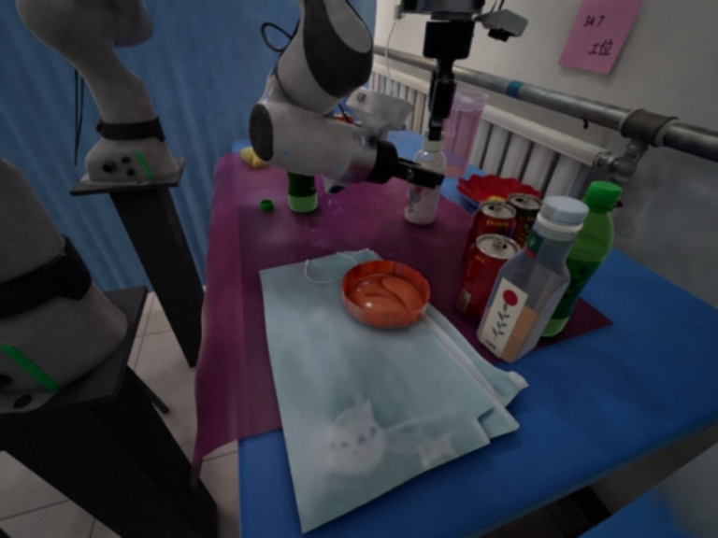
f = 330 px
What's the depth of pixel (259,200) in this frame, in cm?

76.5 cm

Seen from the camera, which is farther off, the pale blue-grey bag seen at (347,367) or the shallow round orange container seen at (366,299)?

The shallow round orange container

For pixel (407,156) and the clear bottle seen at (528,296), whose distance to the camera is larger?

Pixel (407,156)

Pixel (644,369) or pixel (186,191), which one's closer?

Pixel (644,369)

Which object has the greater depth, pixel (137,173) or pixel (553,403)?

Pixel (137,173)

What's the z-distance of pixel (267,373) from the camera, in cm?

39.2 cm

